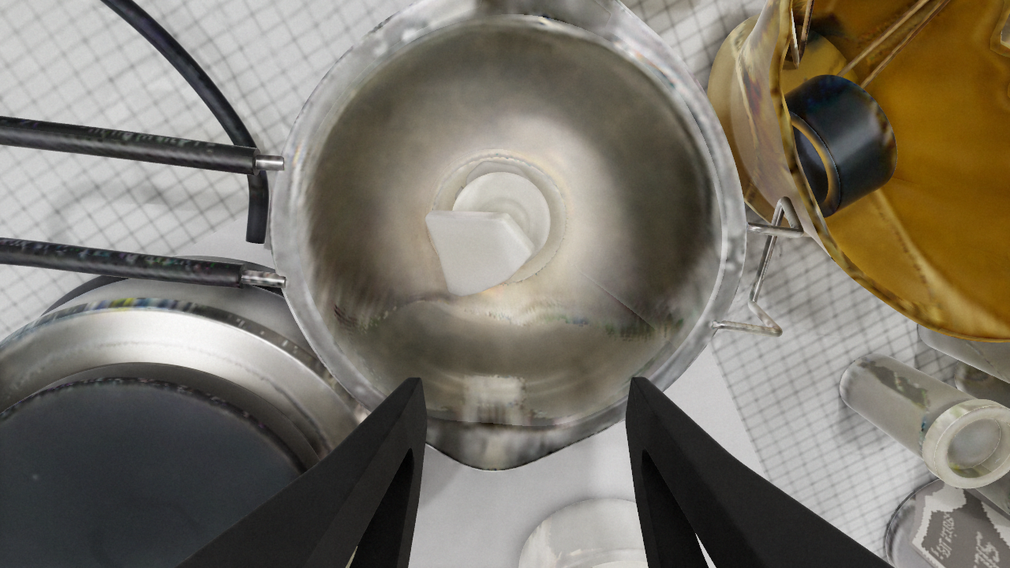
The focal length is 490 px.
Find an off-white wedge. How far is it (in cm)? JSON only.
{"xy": [484, 246], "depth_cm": 16.3}
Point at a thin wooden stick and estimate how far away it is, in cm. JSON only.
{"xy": [859, 57], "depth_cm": 15.9}
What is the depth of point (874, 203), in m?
0.186
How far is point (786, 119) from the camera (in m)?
0.133
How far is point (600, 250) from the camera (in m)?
0.181
